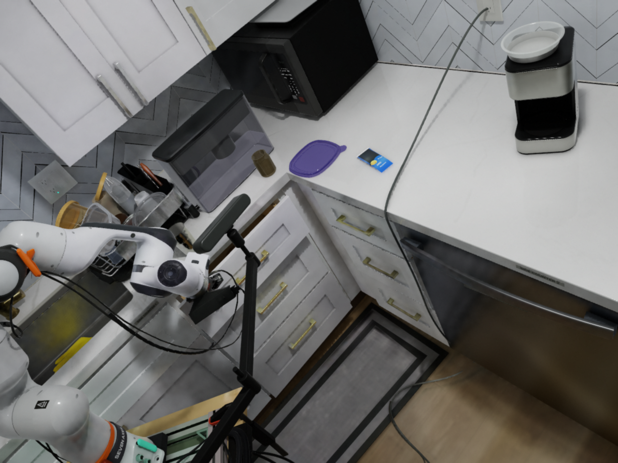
How far away does the large translucent box located at (214,157) sit from the point where this was shot? Tell me briefly.

Somewhere near 5.2 feet.

How far would I have to move to get from the large translucent box located at (214,157) to the brown translucent jar located at (262,167) in a straight line? Tell me briefly.

Just about 0.5 feet.

Depth reading at the brown translucent jar located at (262,167)? Tell me briefly.

Depth: 5.3 feet.

Seen from the camera, which is farther off, point (214,286) or the floor mat located at (340,431)? Tell me briefly.

The floor mat located at (340,431), by depth.

Estimate the camera's range to point (539,18). Tell me briefly.

Around 4.2 feet.

I'm trying to figure out if point (73,383) or point (332,124) is closer to the camera. Which? Tell me briefly.

That would be point (73,383).

